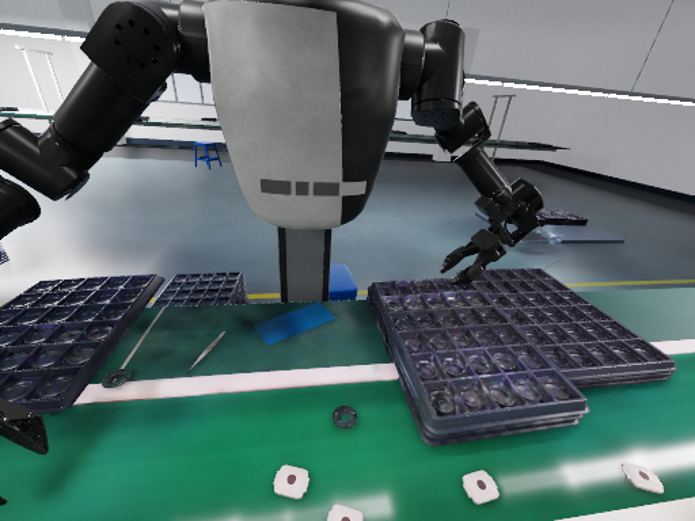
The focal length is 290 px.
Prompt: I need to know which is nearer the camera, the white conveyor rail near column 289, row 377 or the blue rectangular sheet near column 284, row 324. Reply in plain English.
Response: The white conveyor rail, it seems.

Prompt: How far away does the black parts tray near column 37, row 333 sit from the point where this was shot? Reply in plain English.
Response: 64.6 centimeters or so.

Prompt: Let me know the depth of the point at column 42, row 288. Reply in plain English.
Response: About 79.4 centimeters from the camera.

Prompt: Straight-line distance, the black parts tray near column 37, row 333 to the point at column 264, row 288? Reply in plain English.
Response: Straight line: 149.3 centimeters.

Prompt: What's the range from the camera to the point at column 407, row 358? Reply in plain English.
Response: Close to 59.0 centimeters.

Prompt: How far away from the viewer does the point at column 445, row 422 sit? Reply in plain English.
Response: Depth: 47.9 centimeters.

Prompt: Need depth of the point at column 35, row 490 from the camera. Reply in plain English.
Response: Somewhere near 40.5 centimeters.

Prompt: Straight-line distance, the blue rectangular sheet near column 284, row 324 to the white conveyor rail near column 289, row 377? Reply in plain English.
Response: Straight line: 16.4 centimeters.

